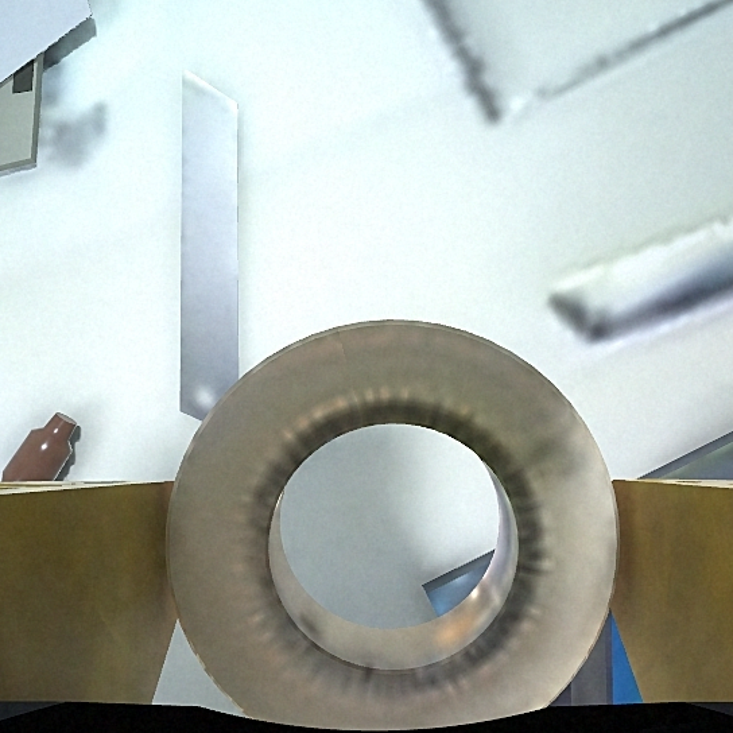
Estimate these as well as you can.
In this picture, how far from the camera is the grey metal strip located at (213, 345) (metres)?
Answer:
0.212 metres.
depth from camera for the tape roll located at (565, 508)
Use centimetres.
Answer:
9.0 centimetres.
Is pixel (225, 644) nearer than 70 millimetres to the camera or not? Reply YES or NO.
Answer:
NO.
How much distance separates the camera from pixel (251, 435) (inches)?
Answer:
3.5 inches.
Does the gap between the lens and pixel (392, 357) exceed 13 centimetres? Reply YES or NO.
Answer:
NO.
